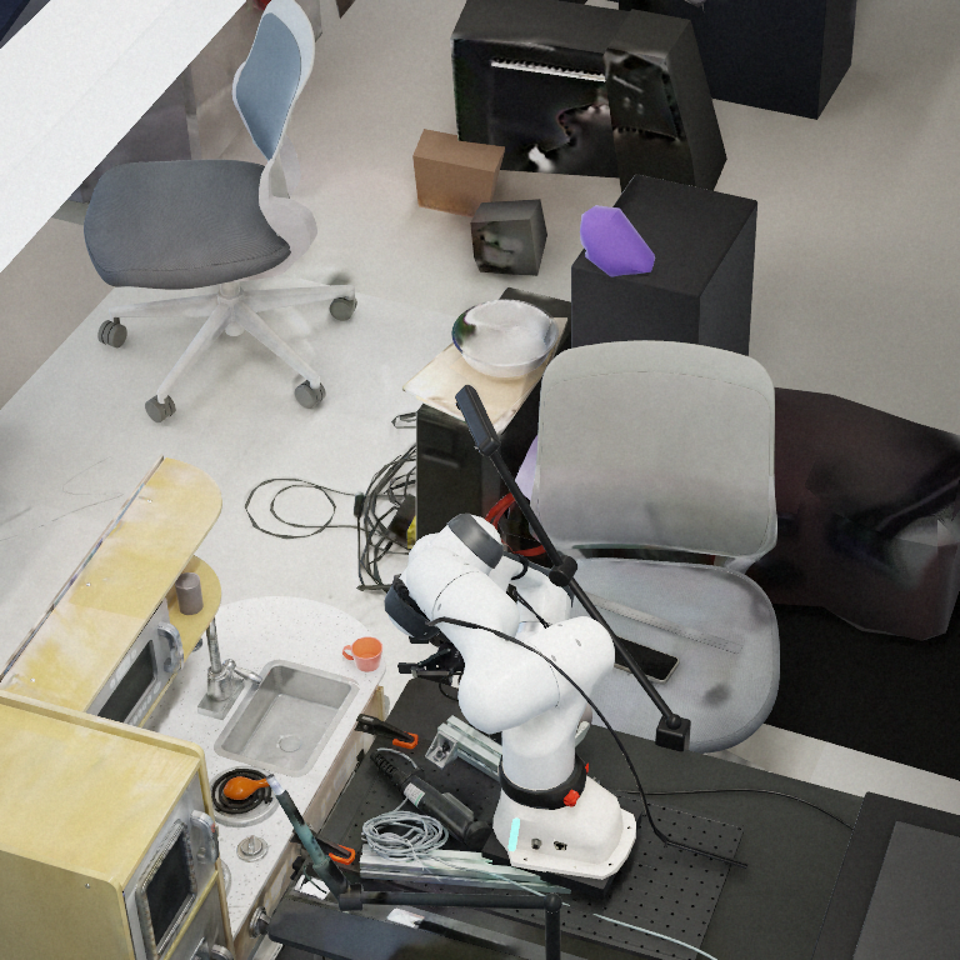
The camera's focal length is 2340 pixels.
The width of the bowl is 0.2 m.
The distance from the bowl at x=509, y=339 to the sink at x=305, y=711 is 1.1 m.
